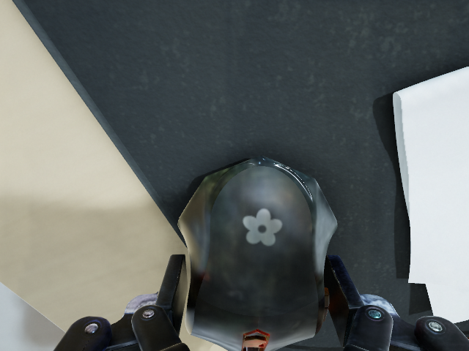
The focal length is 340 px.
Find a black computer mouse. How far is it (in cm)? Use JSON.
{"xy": [244, 258], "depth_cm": 12.5}
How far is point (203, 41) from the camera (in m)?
0.126
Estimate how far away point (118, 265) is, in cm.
19.4
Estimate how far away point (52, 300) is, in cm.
21.0
